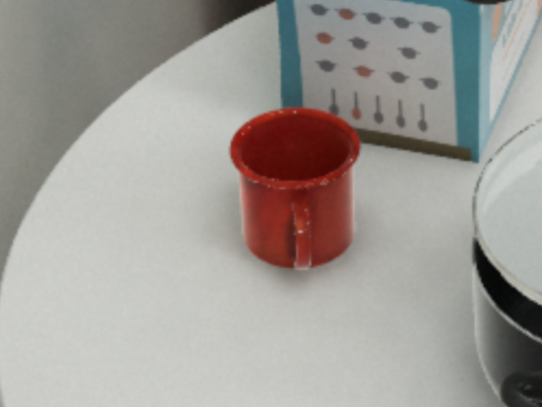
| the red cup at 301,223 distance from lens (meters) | 3.3 |
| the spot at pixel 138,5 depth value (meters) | 4.2 |
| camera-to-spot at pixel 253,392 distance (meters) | 3.3 |
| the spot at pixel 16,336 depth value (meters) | 3.4 |
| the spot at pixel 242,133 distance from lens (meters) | 3.4 |
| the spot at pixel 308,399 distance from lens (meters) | 3.3 |
